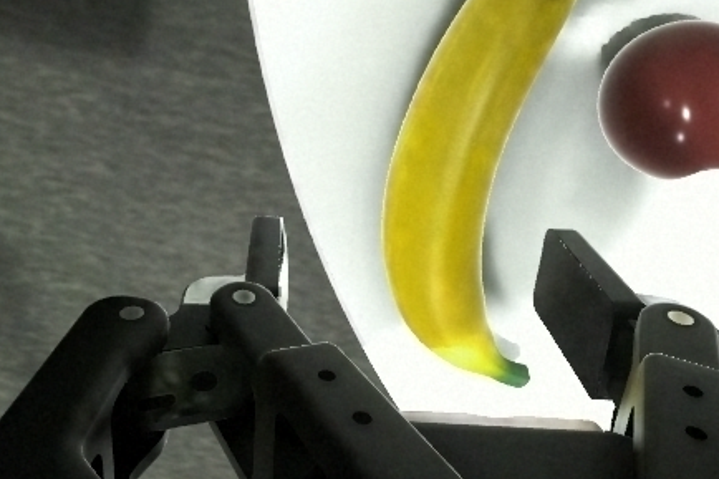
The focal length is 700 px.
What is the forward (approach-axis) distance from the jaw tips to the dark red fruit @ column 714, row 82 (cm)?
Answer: The gripper's remaining advance to be level with the dark red fruit @ column 714, row 82 is 5.9 centimetres.
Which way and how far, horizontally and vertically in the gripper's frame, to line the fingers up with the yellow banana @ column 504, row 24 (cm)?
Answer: The in-plane displacement from the gripper axis to the yellow banana @ column 504, row 24 amounts to 4.1 centimetres right and 4.4 centimetres up.
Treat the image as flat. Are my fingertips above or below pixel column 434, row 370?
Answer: The fingertips appear above pixel column 434, row 370 in the image.
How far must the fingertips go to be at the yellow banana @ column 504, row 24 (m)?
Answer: The gap between the jaw tips and the yellow banana @ column 504, row 24 is about 0.098 metres.
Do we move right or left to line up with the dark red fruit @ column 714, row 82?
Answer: Relative to the gripper, the dark red fruit @ column 714, row 82 is on the right.
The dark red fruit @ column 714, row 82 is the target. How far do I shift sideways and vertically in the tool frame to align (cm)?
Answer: In gripper coordinates, pointing the fingers straight at the dark red fruit @ column 714, row 82 calls for a shift of 10.2 centimetres right and 2.9 centimetres up.
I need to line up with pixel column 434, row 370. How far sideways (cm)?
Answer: The TCP must translate sideways to align with pixel column 434, row 370, by 3.8 centimetres right.
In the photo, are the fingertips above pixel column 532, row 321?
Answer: Yes.
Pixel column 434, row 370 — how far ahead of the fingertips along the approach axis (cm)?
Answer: The gripper's remaining advance to be level with pixel column 434, row 370 is 10.6 centimetres.
